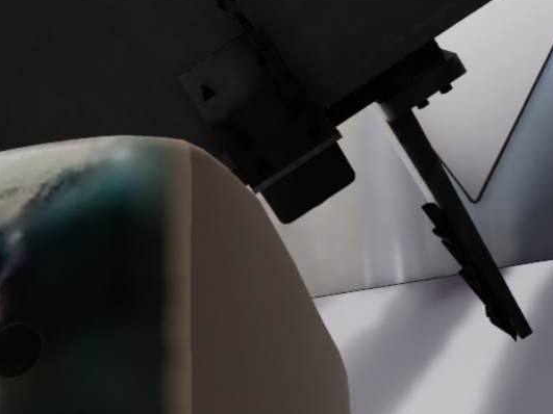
Distance of point (131,400) from the lens? In inches, please. No need to be exact. Number only. -> 9
Distance of point (1,110) from the lens? In inches, please. No need to be exact. Number only. -> 15
Distance of point (318,147) from the lens? In inches, please. No need to be exact. Number only. -> 14
Distance of point (257,261) from the lens? In inches, please. No need to be exact. Number only. -> 11
Distance of point (257,43) from the lens? In inches, please. No need to be exact. Number only. -> 15
Distance of point (181,378) from the lens? In inches, please. No need to be exact. Number only. -> 9
Quick one: depth of point (13,321)? In inches, please. No need to be exact. Number only. -> 9
Kindly provide the distance between point (181,378) and point (257,261). In inches, please. No need to be exact. Number only. -> 2
